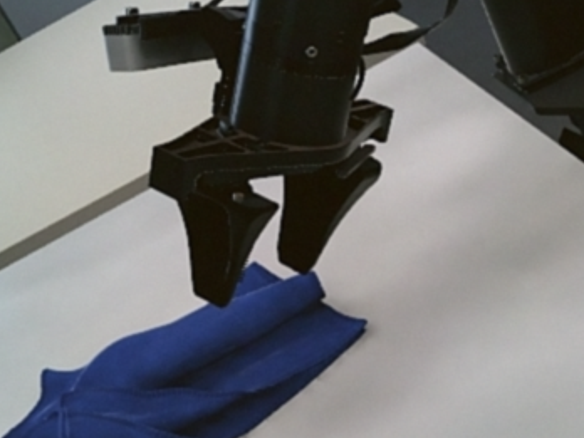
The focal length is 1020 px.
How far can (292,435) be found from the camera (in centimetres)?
68.0

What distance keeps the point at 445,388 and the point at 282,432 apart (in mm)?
117

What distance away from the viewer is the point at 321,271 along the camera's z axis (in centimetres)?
85.4

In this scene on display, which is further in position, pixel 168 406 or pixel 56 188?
pixel 56 188

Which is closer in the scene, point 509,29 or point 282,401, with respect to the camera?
point 282,401

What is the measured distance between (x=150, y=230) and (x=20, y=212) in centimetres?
35.4

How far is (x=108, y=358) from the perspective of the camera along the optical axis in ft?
2.70

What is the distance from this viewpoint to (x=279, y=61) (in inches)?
18.04

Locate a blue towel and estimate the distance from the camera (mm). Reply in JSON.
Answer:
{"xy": [240, 351], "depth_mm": 791}

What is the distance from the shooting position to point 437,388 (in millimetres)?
653

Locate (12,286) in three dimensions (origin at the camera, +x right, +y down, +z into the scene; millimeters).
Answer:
(-322, 77, 1162)

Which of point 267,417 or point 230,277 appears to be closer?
point 230,277

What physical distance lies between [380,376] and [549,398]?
0.426ft

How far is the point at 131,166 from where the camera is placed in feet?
4.36

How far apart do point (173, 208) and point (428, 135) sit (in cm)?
30.9

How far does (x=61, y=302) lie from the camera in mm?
1054

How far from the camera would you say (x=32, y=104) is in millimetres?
1931

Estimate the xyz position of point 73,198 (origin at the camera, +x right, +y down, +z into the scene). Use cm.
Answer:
(-28.8, -2.7, 133.0)
